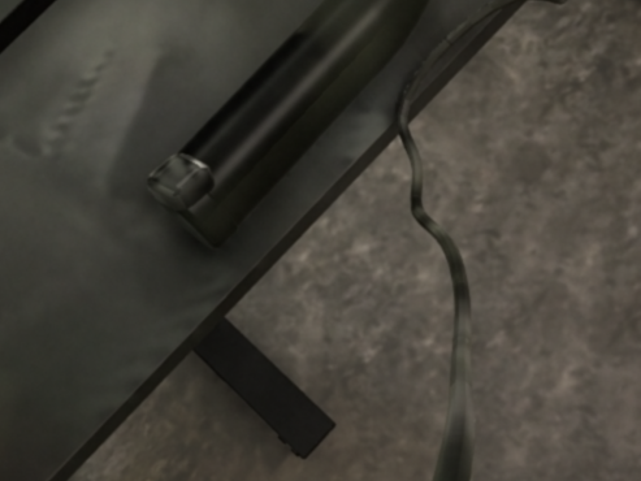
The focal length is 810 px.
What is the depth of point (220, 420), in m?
1.283
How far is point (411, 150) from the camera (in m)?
0.341
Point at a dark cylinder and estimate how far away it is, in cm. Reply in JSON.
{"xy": [277, 92], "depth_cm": 32.3}
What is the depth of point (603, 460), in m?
1.189
